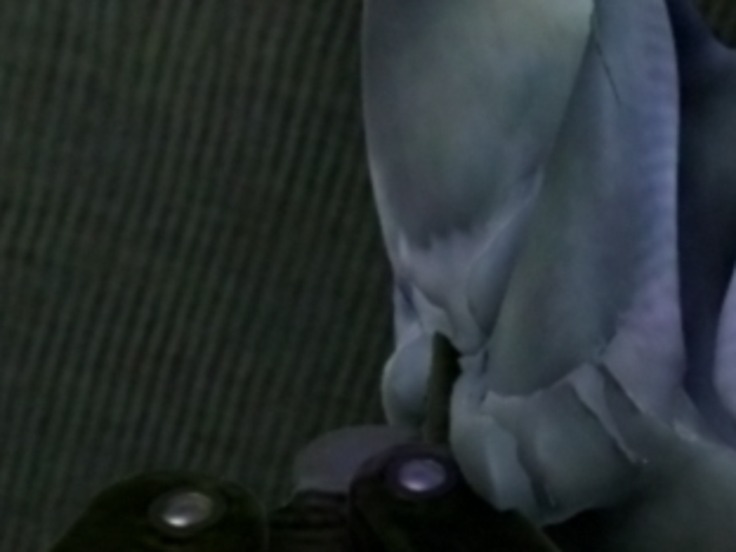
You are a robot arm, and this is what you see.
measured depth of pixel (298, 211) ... 23 centimeters.
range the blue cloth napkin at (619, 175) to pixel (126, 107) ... 11 centimeters.
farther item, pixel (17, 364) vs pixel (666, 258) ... Pixel (17, 364).
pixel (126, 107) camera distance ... 22 centimeters.
